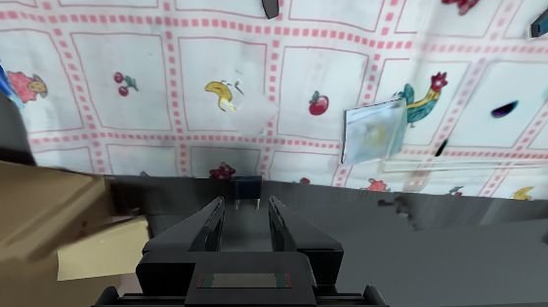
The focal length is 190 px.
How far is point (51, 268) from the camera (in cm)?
14.3
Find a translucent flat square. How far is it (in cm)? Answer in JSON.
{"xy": [367, 125], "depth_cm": 15.3}
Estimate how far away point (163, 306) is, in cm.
6.2
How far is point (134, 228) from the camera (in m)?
0.149
